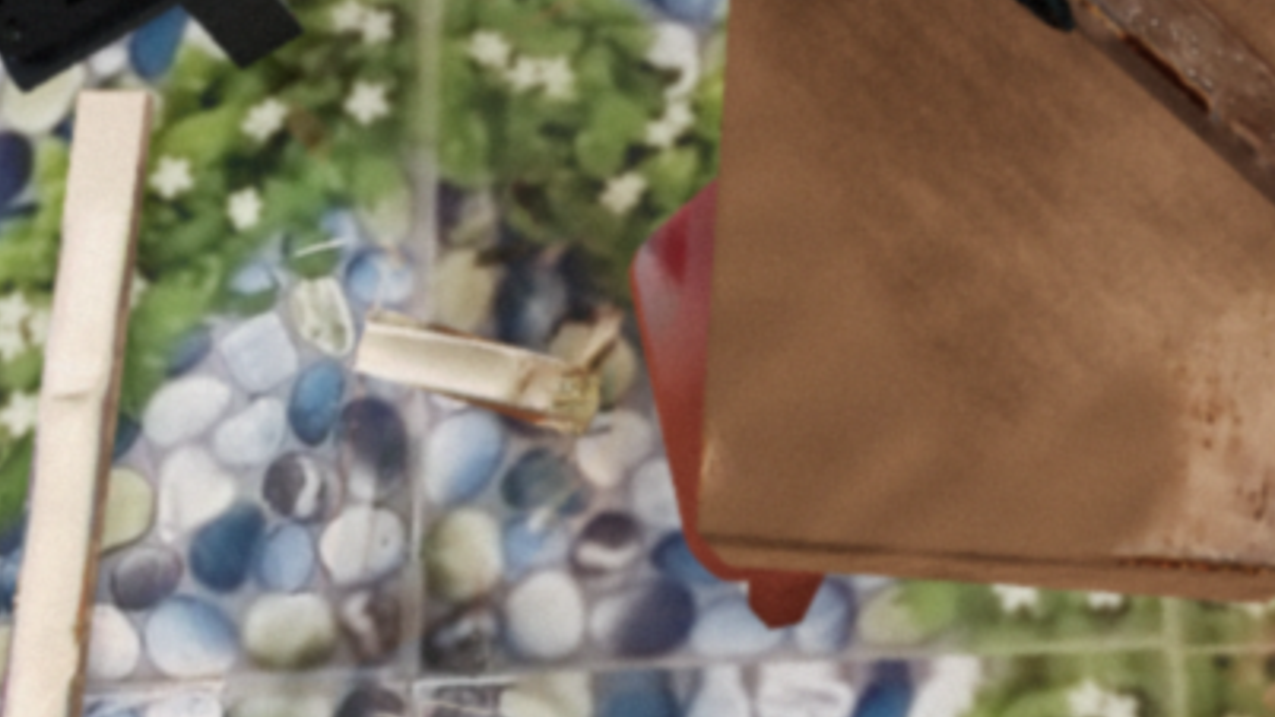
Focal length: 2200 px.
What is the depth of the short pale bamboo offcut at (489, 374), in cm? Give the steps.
True span ≈ 13.7 cm
Endpoints: (361, 336), (598, 406)
Span in pixels = √((598 − 361)² + (406 − 336)²) = 247 px
Depth = focal length × true span ÷ span in pixels = 2200 × 13.7 ÷ 247 = 122.0 cm
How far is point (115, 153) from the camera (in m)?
1.226
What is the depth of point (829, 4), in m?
0.871
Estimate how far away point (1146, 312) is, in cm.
83.2
